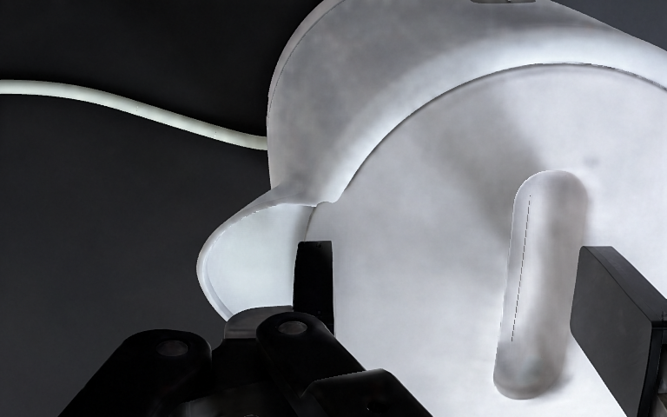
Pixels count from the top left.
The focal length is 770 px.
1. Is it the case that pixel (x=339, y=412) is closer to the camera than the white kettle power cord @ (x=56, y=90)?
Yes
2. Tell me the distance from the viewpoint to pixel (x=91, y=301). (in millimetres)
Somewhere near 375mm.
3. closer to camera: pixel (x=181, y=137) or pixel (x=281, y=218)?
Should be pixel (x=281, y=218).
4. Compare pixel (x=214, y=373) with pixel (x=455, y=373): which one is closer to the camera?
Pixel (x=214, y=373) is nearer the lens.
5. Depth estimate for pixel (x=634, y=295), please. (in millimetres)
Approximately 141mm.
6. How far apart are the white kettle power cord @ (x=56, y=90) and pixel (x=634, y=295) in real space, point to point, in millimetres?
approx 270mm
